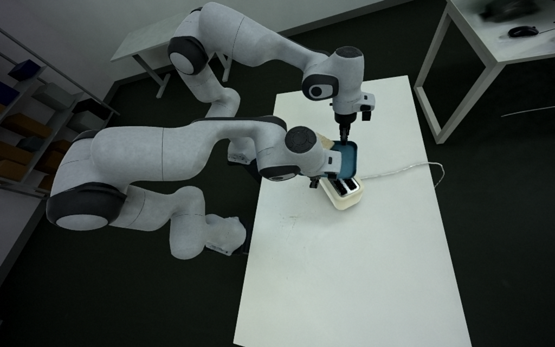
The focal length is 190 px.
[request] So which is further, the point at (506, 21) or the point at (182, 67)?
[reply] The point at (506, 21)
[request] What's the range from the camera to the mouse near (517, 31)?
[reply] 40.2 inches
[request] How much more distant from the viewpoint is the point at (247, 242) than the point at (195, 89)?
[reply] 10.1 inches
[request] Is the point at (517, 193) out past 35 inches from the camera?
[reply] Yes
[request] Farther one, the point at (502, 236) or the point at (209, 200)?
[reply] The point at (209, 200)
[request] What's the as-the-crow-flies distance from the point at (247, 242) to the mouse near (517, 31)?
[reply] 71.2 inches
